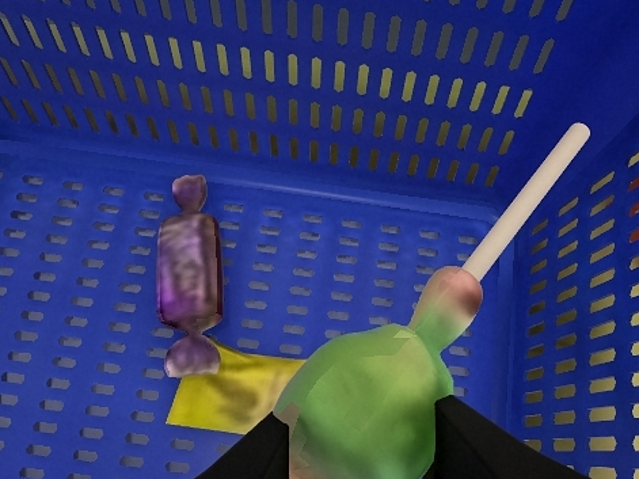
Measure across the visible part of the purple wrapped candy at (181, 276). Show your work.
True span ≈ 2.4 cm
Edges: (156, 276), (223, 276)
Apparent span = 223 - 156 = 67 px
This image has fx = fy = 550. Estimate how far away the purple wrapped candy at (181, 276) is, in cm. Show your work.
Distance from the camera = focal length · true span / apparent span = 550 · 2.4 / 67 = 19.7 cm
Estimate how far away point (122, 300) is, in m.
0.208
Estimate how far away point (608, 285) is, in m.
0.162
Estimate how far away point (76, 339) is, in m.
0.207
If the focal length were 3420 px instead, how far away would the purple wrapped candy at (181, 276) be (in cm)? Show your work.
Distance from the camera = focal length · true span / apparent span = 3420 · 2.4 / 67 = 122.5 cm
